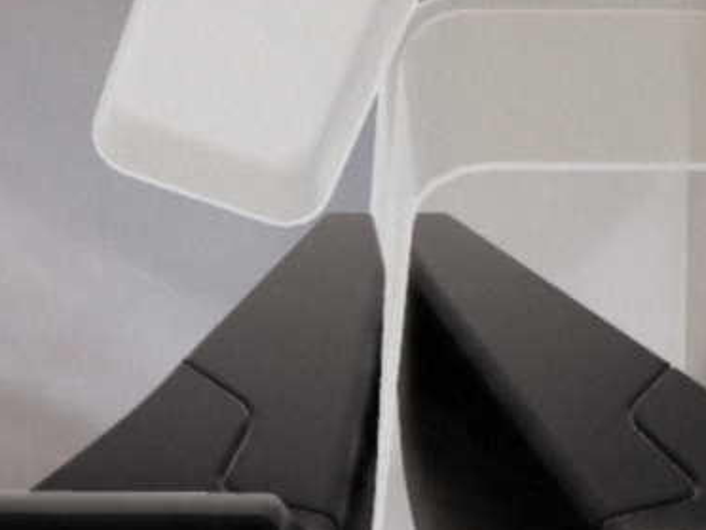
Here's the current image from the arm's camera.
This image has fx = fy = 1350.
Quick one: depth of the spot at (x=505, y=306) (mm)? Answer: Around 87 mm.
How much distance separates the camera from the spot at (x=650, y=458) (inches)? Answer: Around 2.6 in.
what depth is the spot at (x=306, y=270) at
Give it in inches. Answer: Around 3.7 in.
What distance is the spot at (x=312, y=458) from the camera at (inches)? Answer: Around 2.6 in.
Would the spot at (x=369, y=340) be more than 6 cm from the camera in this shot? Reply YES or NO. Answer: YES.
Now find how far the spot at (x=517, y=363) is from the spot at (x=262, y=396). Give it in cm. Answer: Around 1.5 cm.
